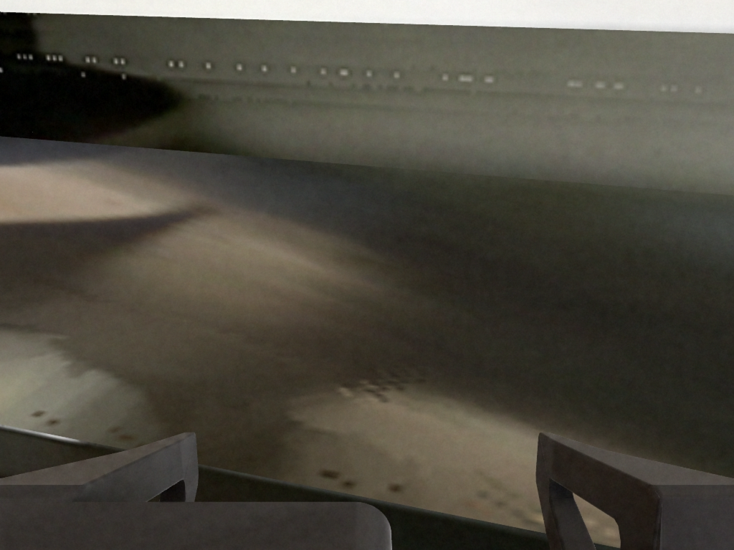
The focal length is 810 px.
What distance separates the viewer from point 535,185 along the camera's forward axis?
657 mm

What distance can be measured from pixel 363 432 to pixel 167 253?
0.231 m

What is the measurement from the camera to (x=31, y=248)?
48.5cm

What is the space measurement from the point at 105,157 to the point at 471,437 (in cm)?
54.8

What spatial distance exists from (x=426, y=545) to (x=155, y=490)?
0.108 meters

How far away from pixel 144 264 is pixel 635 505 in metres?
0.364

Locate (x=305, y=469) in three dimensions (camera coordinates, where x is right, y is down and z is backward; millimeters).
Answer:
(-20, 64, -268)

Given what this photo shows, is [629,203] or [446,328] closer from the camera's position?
[446,328]

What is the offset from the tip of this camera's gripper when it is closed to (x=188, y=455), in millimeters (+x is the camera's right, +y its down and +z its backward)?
(-44, -3, 11)

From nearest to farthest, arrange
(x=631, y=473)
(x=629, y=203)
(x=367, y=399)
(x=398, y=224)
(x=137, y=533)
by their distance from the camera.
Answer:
(x=137, y=533) → (x=631, y=473) → (x=367, y=399) → (x=398, y=224) → (x=629, y=203)

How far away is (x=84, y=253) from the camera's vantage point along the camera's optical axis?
47.8 centimetres

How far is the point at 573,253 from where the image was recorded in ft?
1.605

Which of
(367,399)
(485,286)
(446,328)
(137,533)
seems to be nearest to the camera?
(137,533)

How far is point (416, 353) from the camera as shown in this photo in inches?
13.94

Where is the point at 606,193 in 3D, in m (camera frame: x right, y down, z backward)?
(0.187, -0.064, -0.633)

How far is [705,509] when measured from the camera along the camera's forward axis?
0.134 metres

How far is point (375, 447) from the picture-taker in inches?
11.10

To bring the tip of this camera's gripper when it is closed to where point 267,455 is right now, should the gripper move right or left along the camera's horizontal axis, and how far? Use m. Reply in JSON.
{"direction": "left", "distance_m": 0.034}

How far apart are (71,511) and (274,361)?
0.705 ft

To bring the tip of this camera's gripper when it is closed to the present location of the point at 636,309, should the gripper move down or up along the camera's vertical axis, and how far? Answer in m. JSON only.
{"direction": "up", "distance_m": 0.030}

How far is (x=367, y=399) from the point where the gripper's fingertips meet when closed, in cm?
10.2

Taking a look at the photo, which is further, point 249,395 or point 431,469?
point 249,395

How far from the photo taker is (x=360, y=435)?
0.949ft

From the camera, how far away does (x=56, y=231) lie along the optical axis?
1.698 ft

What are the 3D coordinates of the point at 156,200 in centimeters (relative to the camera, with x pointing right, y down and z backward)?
(-15.4, -5.4, -59.3)

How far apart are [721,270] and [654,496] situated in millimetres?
367

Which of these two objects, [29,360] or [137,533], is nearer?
[137,533]
